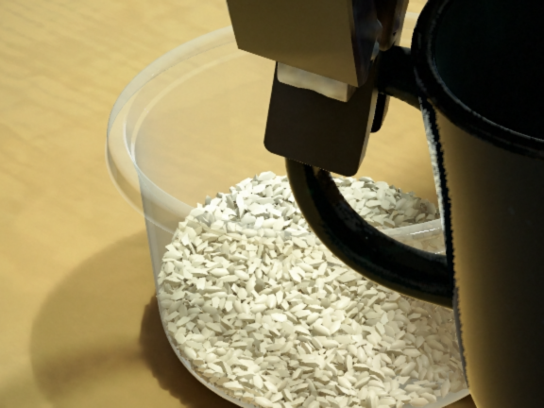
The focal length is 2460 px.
distance camera point (116,79)
Answer in a sentence. Seen from the camera, point (116,79) lies at a depth of 90.9 cm.
How far away from the viewer does point (392,246) sit? Answer in a sentence. The scene depth at point (392,246) is 56.7 cm.
Please report the distance between the lens and point (25,400). Answer in a sentence. The depth of point (25,400) is 74.2 cm.
From the camera, how far is point (541,234)? Answer in a sentence. The camera's distance to point (541,234) comes out to 48.4 cm.
Which object has the greater depth, point (79,116) or point (310,160)? Answer in a sentence. For point (79,116) versus point (310,160), the deeper object is point (79,116).
Distance of point (116,79) relative to point (541,234)? Answer in a sentence. The direct distance between point (541,234) and point (116,79) works out to 44.3 cm.
